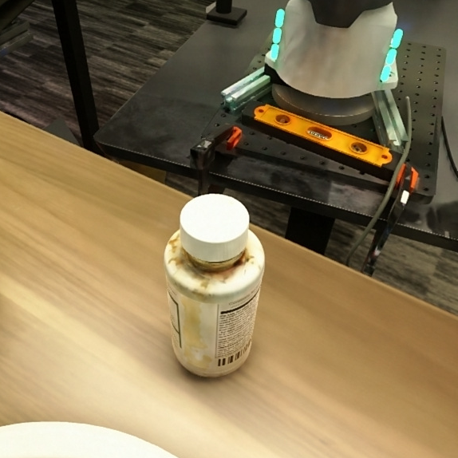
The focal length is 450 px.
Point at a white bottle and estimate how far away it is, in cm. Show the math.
Location: (203, 312)
Endpoints: (169, 304), (257, 303)
Span in pixels = sqrt((257 - 169)^2 + (304 - 303)^2) = 88 px
Physical span ≈ 3.8 cm
Distance from the camera = focal length * physical span / span in pixels = 450 * 3.8 / 88 = 19.4 cm
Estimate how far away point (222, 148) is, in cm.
60.6
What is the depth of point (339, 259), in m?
1.673
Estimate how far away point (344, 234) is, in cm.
176.0
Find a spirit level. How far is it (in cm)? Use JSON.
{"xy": [298, 132], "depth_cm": 59.3}
